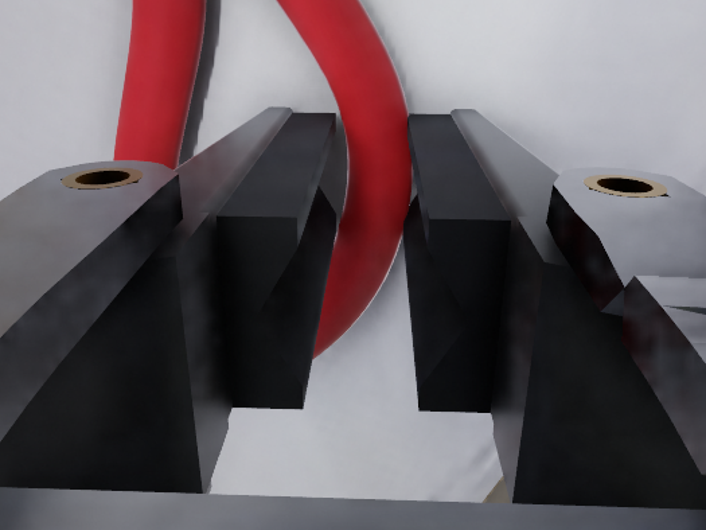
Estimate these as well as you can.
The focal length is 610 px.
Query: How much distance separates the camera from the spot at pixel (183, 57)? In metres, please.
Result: It's roughly 0.099 metres from the lens.
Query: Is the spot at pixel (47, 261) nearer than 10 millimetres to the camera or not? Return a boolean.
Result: False
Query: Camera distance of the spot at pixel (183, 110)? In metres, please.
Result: That's 0.104 metres.
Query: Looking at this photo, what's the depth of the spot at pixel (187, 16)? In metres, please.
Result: I'd estimate 0.096 metres.
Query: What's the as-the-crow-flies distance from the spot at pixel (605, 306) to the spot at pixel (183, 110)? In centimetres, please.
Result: They're about 8.5 centimetres apart.
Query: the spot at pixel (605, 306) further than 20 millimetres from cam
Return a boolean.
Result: True
